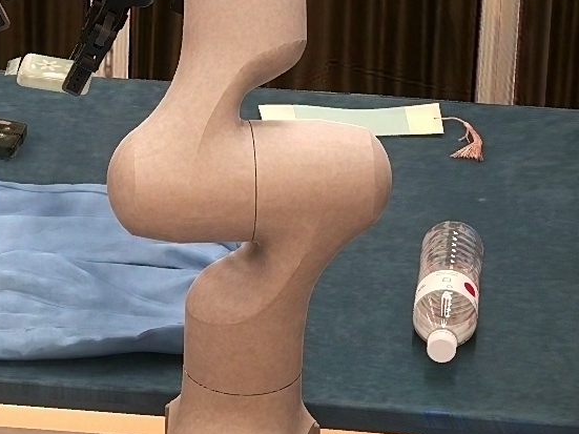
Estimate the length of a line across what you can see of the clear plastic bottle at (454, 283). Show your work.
Physical span: about 6.3 cm
Opposite edges: (418, 280), (480, 286)
Span in the image = sqrt((480 - 418)^2 + (286 - 280)^2) = 62 px
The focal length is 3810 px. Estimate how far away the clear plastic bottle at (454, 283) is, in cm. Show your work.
Distance from the camera = focal length * physical span / span in the image = 3810 * 6.3 / 62 = 387.1 cm
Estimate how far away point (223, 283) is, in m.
3.476
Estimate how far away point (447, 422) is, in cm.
377.0
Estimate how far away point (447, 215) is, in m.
4.133
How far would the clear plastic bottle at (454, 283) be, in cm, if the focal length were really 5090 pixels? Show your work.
Distance from the camera = focal length * physical span / span in the image = 5090 * 6.3 / 62 = 517.2 cm
